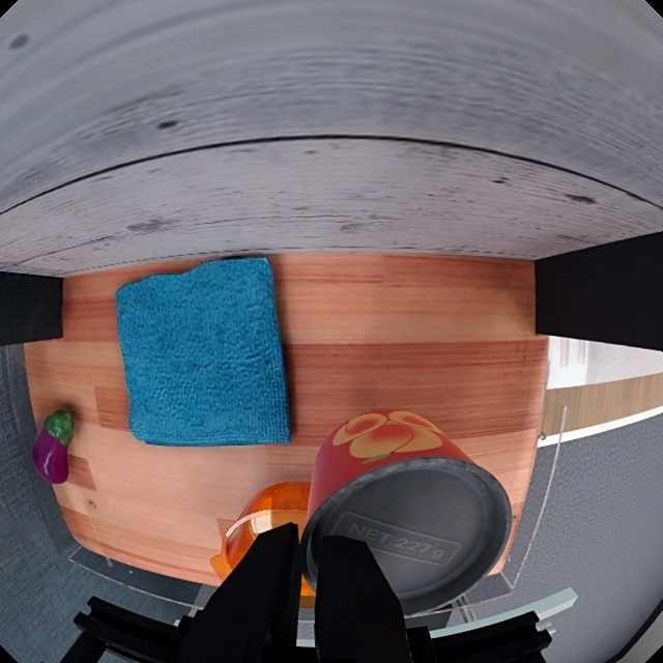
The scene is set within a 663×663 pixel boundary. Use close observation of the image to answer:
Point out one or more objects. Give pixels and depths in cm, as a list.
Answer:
- purple eggplant (56, 425): 15.6 cm
- blue folded cloth (194, 382): 16.5 cm

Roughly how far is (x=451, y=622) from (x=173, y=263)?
5.107 ft

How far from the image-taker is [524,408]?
0.174 metres

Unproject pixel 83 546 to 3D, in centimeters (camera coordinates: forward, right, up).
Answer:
(18.5, -24.1, -20.8)

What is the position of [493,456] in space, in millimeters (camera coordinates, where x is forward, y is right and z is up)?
(176, 106, -82)

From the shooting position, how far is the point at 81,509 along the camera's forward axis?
18.2cm

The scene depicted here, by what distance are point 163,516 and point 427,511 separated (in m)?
0.200

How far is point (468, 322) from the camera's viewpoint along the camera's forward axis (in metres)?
0.171

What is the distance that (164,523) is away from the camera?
0.181 metres

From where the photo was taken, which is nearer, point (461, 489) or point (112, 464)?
point (461, 489)

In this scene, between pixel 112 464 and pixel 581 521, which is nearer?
pixel 112 464

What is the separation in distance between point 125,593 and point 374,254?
0.499 meters

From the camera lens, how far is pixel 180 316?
16.3cm

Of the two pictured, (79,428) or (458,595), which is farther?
(79,428)

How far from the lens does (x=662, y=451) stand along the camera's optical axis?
80.7 centimetres

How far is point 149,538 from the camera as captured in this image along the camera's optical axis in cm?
18.2

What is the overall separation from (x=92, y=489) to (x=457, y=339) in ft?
0.962

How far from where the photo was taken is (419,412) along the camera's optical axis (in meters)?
0.174
